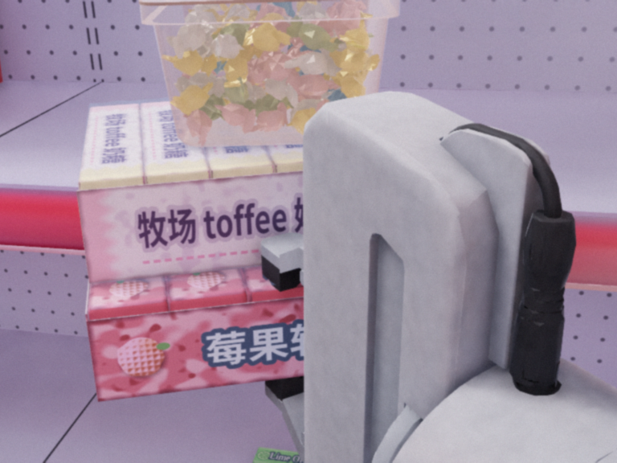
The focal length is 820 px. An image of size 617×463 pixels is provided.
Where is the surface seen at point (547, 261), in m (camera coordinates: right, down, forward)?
(0.054, 0.007, 0.188)

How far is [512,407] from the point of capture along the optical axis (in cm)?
19.9

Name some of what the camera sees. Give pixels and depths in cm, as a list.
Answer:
- red candy box (207, 337): 30.6 cm

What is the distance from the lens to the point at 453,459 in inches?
7.66

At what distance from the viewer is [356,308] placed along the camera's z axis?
9.43 inches

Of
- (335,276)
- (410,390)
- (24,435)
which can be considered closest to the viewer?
(410,390)

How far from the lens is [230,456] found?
736 millimetres

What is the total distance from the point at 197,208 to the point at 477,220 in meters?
0.137

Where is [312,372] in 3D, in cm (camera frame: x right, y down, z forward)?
(0.1, 4.7, 27.2)

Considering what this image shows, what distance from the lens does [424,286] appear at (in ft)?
0.682

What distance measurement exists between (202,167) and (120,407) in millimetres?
559

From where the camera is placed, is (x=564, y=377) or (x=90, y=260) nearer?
(x=564, y=377)

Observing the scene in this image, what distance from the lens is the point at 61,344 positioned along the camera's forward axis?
3.019 ft

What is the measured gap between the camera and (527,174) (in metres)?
0.189

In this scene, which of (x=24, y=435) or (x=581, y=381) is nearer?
(x=581, y=381)

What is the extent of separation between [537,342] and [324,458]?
10.8 centimetres

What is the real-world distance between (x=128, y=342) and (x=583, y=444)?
0.566ft

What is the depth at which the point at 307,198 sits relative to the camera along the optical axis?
25.1 centimetres
